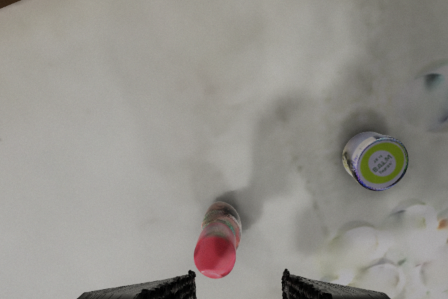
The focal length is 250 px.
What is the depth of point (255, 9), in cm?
18.1
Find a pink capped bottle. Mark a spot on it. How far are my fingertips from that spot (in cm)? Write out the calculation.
Where the fingertips would meet: pixel (239, 285), depth ≈ 14.2 cm
Pink capped bottle: pixel (232, 218), depth ≈ 18.8 cm
Forward = object depth - fingertip depth = 18.8 - 14.2 = 4.6 cm
Right of the fingertips ≈ -0.7 cm
Down from the fingertips ≈ -2.4 cm
Total distance = sqrt(forward^2 + right^2 + down^2) = sqrt(4.6^2 + (-0.7)^2 + (-2.4)^2) = 5.2 cm
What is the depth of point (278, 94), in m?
0.194
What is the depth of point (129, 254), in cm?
22.1
